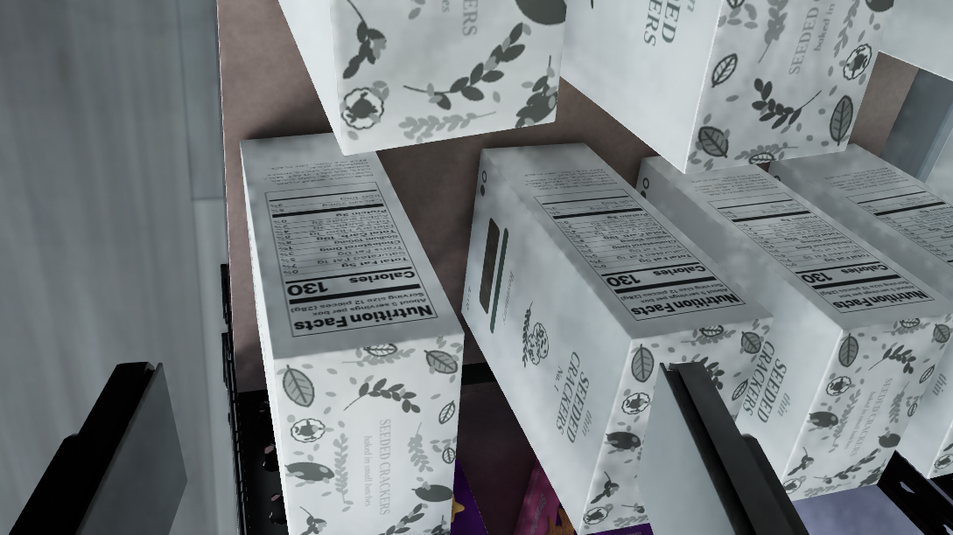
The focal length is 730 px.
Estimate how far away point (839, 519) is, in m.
0.60
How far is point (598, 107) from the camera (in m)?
0.43
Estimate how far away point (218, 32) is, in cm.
35.6
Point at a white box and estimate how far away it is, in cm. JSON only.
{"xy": [363, 356], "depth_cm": 24.8}
